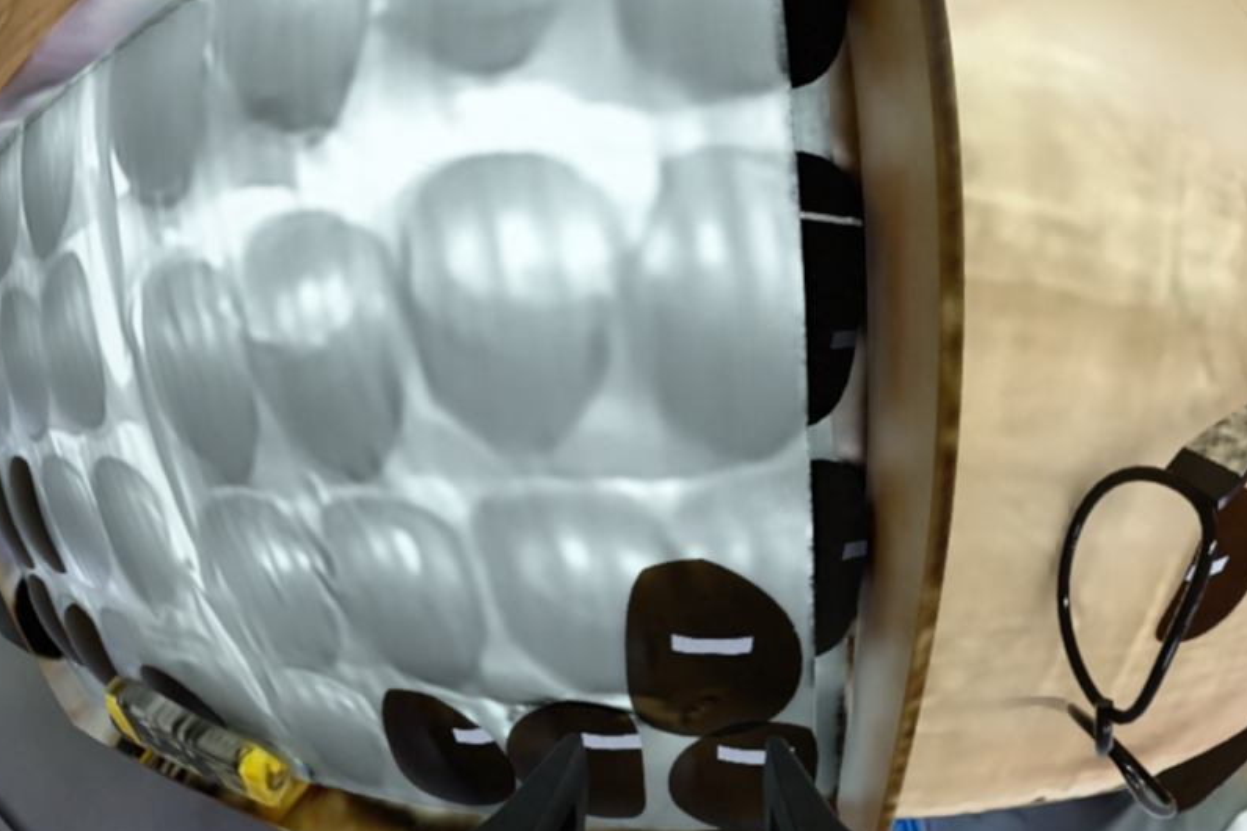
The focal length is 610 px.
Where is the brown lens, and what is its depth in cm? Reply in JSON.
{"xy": [734, 634], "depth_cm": 14.0}
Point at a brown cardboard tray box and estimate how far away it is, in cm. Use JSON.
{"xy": [913, 491], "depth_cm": 10.3}
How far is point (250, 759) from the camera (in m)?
0.170
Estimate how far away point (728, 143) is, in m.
0.102
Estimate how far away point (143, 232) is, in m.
0.109
